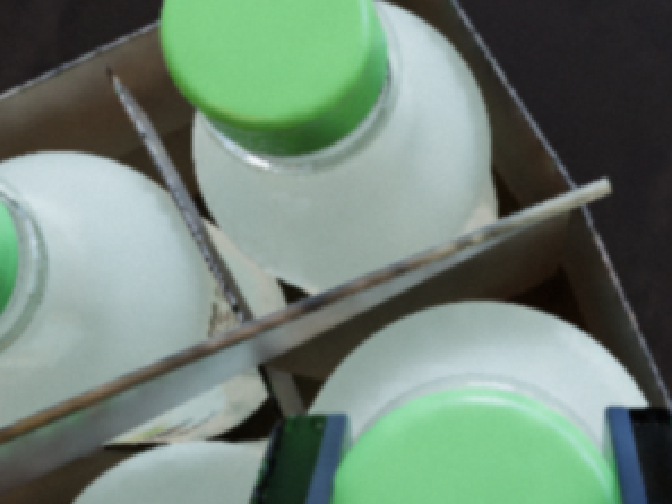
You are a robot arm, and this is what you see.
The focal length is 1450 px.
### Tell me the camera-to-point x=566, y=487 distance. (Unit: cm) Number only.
11.5

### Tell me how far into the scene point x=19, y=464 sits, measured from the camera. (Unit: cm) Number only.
20.0

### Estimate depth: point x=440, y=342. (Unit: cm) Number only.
17.6

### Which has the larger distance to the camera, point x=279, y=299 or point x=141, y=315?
point x=279, y=299

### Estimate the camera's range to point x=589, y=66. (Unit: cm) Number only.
33.4

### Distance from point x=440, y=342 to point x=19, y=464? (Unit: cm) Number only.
6.2

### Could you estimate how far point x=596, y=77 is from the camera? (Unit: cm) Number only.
33.3

